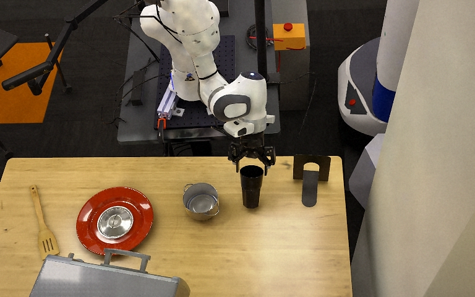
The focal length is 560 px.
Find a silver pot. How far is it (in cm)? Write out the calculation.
Position in the image: (203, 209)
Endpoints: (201, 182), (201, 220)
Size in the image = 220 - 182 = 38 px
True size ≈ 12.6 cm
Depth = focal length · true size / size in the image = 560 · 12.6 / 38 = 185.7 cm
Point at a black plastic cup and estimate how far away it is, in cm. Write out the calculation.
Position in the image: (248, 190)
Endpoints: (251, 165), (251, 208)
Size in the image = 208 - 165 = 43 px
True size ≈ 14.2 cm
Depth = focal length · true size / size in the image = 560 · 14.2 / 43 = 184.9 cm
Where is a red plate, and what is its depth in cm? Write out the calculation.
Position in the image: (141, 204)
Endpoints: (76, 228), (153, 212)
Size in the image = √((153 - 76)² + (228 - 212)²) = 79 px
True size ≈ 25.7 cm
Depth = focal length · true size / size in the image = 560 · 25.7 / 79 = 182.2 cm
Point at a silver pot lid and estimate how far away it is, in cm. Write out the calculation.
Position in the image: (117, 224)
Endpoints: (102, 235), (128, 209)
Size in the image = √((128 - 102)² + (235 - 209)²) = 37 px
True size ≈ 12.1 cm
Depth = focal length · true size / size in the image = 560 · 12.1 / 37 = 183.1 cm
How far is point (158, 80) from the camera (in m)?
2.195
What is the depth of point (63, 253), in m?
1.824
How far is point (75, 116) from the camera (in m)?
3.068
